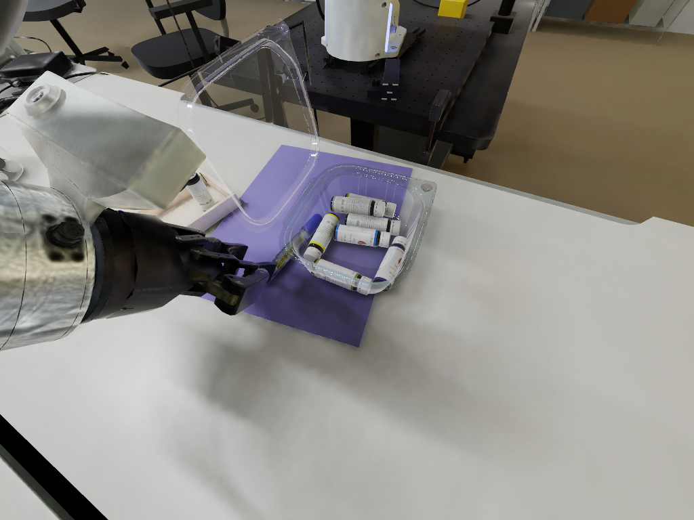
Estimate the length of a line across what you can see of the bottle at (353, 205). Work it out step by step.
True size ≈ 6.4 cm
Endpoints: (330, 203), (373, 208)
Size in the image = √((373 − 330)² + (208 − 203)²) = 43 px
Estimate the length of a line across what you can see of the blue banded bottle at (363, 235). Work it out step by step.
True size ≈ 6.4 cm
Endpoints: (333, 231), (380, 238)
Size in the image = √((380 − 333)² + (238 − 231)²) = 48 px
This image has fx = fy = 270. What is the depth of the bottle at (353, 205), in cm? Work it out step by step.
Distance from the camera = focal length × true size ÷ size in the image = 270 × 6.4 ÷ 43 = 40.2 cm
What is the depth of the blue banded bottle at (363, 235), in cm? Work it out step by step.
Distance from the camera = focal length × true size ÷ size in the image = 270 × 6.4 ÷ 48 = 36.0 cm
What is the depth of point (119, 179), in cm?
12.4
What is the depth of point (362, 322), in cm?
31.9
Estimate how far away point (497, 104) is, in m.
0.55
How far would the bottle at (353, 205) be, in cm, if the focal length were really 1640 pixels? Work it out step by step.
Distance from the camera = focal length × true size ÷ size in the image = 1640 × 6.4 ÷ 43 = 244.1 cm
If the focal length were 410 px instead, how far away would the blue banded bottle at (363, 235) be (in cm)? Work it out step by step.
Distance from the camera = focal length × true size ÷ size in the image = 410 × 6.4 ÷ 48 = 54.7 cm
